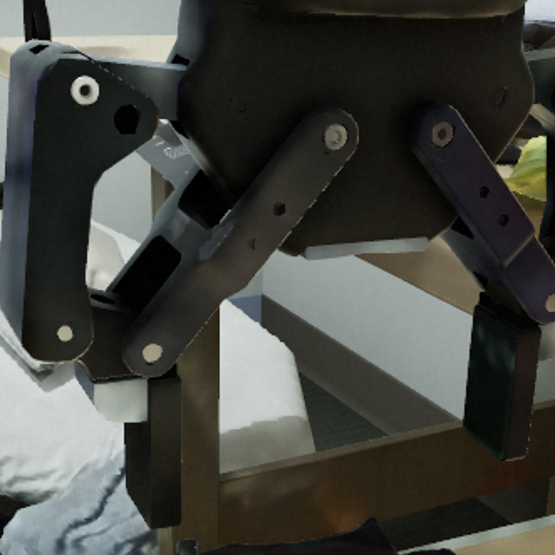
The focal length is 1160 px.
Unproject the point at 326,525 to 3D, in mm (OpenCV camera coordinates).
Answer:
(57, 295, 1352)

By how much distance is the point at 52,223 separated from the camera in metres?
0.225

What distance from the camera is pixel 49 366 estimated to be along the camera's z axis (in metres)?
1.500

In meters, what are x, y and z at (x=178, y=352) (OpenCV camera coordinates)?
(-0.021, 0.016, 0.244)

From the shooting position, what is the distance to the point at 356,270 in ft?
6.974

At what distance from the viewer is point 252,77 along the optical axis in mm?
234

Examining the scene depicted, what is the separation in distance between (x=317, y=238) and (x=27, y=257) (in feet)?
0.203

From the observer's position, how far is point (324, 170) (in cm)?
23.9

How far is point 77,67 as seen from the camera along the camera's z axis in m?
0.218

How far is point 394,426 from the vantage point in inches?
81.11

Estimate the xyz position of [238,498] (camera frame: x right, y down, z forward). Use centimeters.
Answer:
(-4.3, 24.7, 128.0)

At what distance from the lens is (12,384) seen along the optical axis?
1522 mm

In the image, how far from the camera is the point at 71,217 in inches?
8.91
